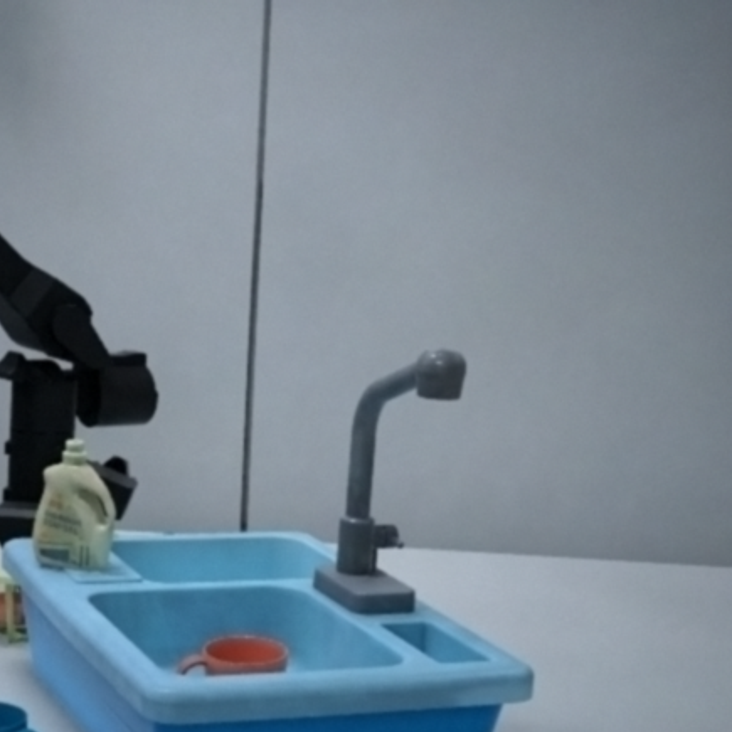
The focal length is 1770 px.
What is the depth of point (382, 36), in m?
1.801
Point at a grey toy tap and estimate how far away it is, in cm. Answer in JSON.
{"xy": [355, 546], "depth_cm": 128.3}
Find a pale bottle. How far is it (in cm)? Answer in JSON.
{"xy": [69, 509], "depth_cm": 129.8}
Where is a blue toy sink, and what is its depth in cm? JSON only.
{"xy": [254, 596], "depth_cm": 130.5}
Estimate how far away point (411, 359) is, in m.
1.853
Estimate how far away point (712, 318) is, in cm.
182.8
